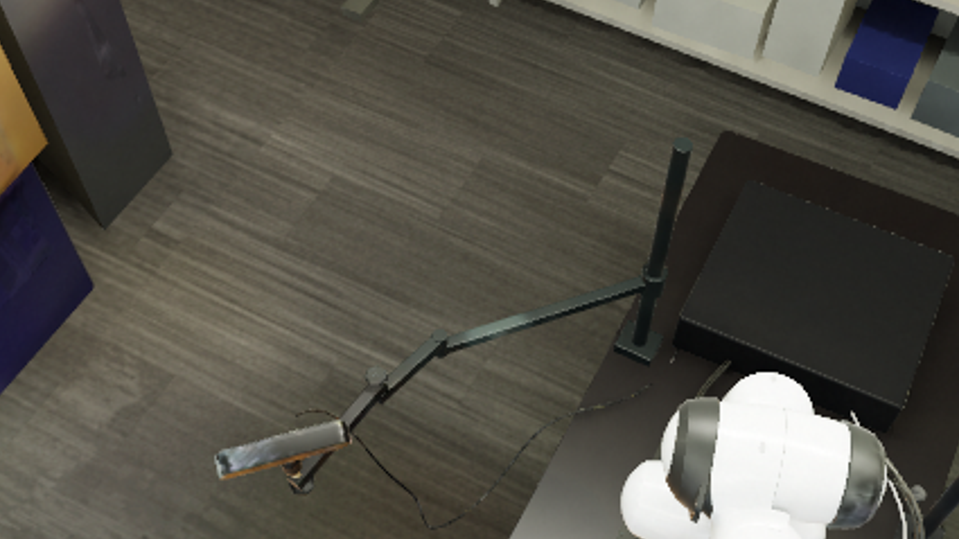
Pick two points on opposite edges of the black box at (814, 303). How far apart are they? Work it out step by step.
Physical span ~ 40.0 cm
Edges: (706, 260), (924, 347)
Apparent span = sqrt((924 - 706)**2 + (347 - 260)**2) = 235 px
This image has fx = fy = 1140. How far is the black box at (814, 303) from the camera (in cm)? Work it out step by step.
Depth = focal length * physical span / apparent span = 1140 * 40.0 / 235 = 194.0 cm
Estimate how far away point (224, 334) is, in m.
2.93
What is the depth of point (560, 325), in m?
2.98
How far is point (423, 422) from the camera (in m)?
2.82
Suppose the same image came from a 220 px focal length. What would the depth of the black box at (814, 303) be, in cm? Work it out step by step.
Depth = focal length * physical span / apparent span = 220 * 40.0 / 235 = 37.4 cm
